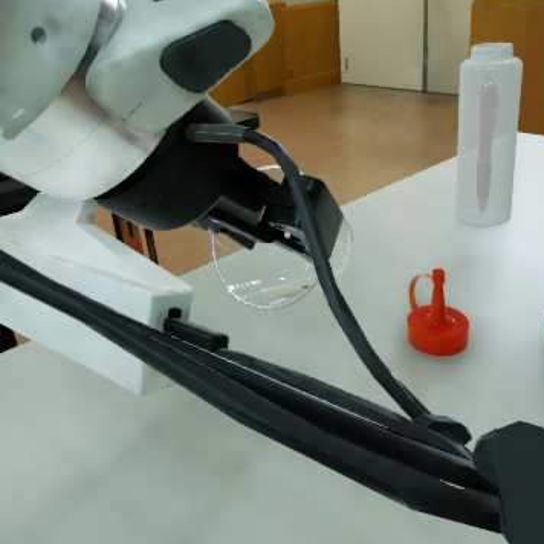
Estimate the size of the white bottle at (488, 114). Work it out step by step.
Actual size ≈ 16.9 cm
Edge pixels: (483, 225), (492, 43)
Size in pixels = √((492 − 483)² + (225 − 43)²) = 182 px
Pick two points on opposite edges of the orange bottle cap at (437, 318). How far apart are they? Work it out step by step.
Actual size ≈ 5.7 cm
Edge pixels: (437, 269), (437, 355)
Size in pixels = 355 − 269 = 86 px
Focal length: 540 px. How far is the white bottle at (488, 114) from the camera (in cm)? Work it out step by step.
Distance = focal length × actual size ÷ size in pixels = 540 × 16.9 ÷ 182 = 50.1 cm
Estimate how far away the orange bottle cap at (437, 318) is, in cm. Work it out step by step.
Distance = focal length × actual size ÷ size in pixels = 540 × 5.7 ÷ 86 = 35.8 cm
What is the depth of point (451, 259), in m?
0.476
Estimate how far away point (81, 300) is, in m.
0.087
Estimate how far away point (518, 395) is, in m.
0.321
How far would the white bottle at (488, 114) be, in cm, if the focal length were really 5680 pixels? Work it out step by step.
Distance = focal length × actual size ÷ size in pixels = 5680 × 16.9 ÷ 182 = 527.4 cm
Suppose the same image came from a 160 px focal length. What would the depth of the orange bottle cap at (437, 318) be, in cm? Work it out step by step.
Distance = focal length × actual size ÷ size in pixels = 160 × 5.7 ÷ 86 = 10.6 cm
